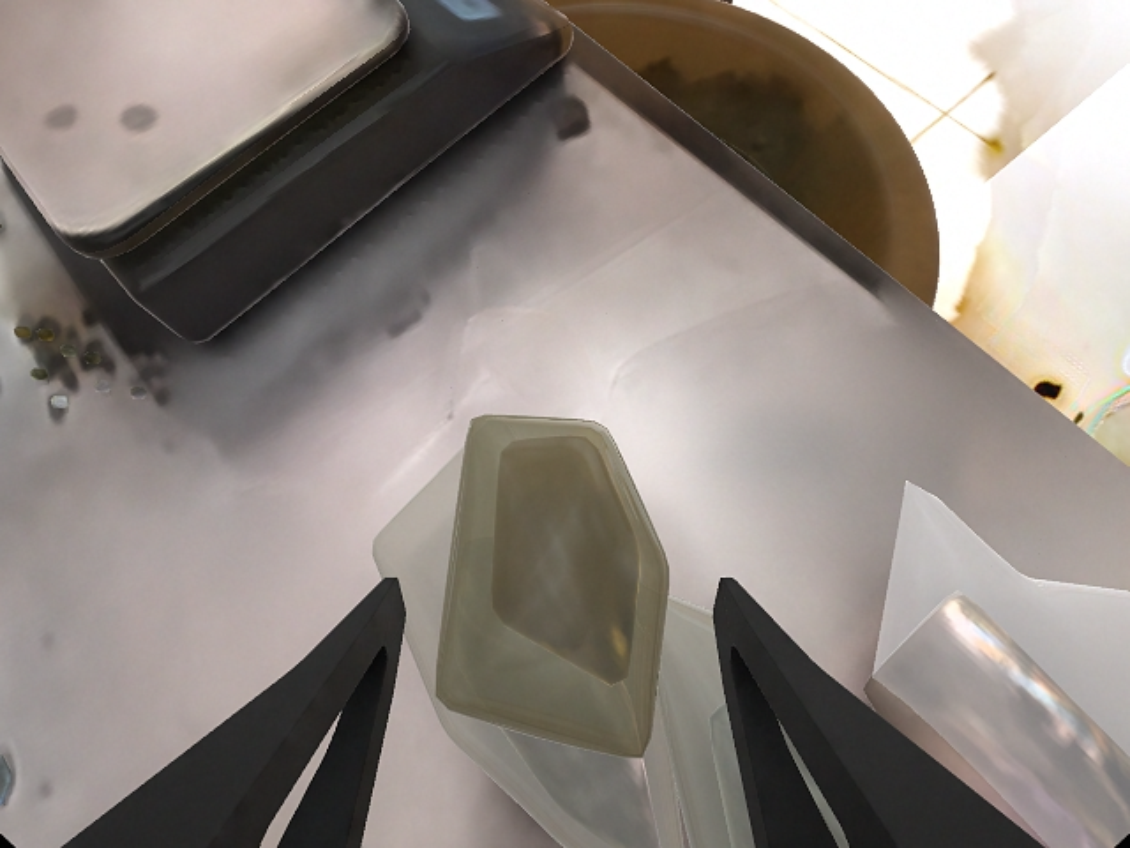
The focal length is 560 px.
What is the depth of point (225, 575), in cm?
18.7
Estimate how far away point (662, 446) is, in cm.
20.0
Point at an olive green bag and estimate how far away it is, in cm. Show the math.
Pixel: (592, 633)
Opposite edges: (539, 738), (577, 418)
Apparent span = sqrt((577 - 539)^2 + (738 - 418)^2) = 322 px
Physical span: about 7.3 cm
Depth = focal length * physical span / apparent span = 560 * 7.3 / 322 = 12.7 cm
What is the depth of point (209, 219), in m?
0.193
